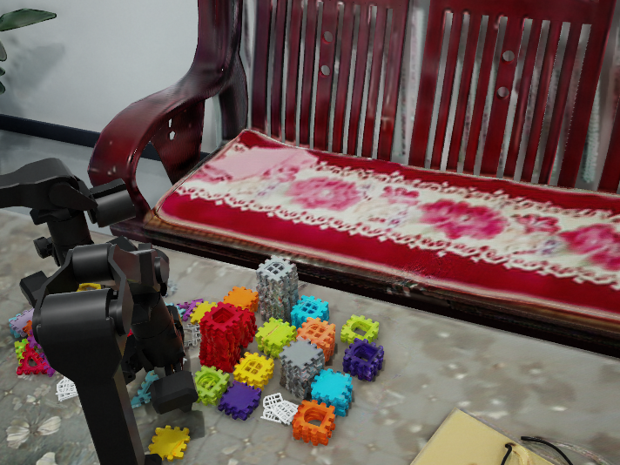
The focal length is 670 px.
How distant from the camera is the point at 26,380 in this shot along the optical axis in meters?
1.08

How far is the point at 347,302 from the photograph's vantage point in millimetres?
1186

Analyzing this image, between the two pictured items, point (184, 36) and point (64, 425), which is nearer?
point (64, 425)

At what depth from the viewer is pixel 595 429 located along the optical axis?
956mm

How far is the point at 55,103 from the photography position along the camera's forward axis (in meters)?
2.55

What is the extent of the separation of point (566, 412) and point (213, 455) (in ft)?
1.69

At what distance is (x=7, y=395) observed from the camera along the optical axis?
105.5cm

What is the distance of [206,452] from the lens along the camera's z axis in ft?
3.14

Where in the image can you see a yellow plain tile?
(165, 441)

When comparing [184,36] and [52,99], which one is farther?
[52,99]

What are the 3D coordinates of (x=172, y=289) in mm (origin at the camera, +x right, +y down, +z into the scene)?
(-253, 105, 1235)

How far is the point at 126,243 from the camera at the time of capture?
112.6 centimetres

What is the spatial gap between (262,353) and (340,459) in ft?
0.77

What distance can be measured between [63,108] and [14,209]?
477mm

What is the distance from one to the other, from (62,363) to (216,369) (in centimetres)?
46.5

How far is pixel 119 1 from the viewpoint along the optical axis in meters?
2.15

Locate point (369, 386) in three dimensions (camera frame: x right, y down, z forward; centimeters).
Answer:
(9.2, 23.8, 103.7)

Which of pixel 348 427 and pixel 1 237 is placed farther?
pixel 1 237
